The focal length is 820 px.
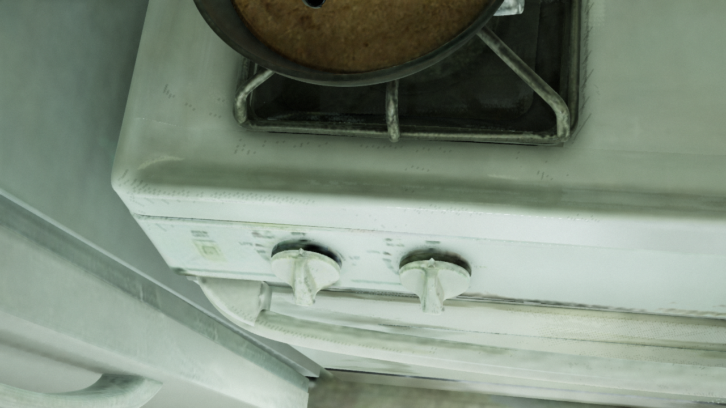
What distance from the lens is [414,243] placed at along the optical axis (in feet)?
1.76

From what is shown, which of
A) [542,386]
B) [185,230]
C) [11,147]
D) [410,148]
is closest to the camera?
[11,147]

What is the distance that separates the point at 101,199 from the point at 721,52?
1.404 ft

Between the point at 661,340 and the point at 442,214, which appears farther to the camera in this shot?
the point at 661,340

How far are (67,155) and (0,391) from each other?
0.16m

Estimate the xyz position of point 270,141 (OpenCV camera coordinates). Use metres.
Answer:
(-0.060, -0.041, 0.535)

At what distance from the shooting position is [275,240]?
559 millimetres

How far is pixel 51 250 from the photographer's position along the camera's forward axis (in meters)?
0.53

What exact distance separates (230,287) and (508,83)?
0.26 meters

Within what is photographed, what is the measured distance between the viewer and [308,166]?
524 millimetres

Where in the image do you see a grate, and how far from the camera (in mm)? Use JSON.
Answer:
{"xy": [394, 132], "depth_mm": 508}

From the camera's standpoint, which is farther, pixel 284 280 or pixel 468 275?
pixel 284 280

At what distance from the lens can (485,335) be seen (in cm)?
75.7

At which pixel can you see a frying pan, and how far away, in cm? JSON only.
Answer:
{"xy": [237, 34], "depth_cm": 48.6}

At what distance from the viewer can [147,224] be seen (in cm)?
56.1

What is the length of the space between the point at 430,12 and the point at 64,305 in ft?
1.01

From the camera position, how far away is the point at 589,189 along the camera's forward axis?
492mm

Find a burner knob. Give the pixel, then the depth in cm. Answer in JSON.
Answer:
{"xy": [309, 268], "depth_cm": 55.0}

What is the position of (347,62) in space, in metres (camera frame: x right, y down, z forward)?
(-0.009, -0.083, 0.480)

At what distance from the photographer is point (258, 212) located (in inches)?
20.76
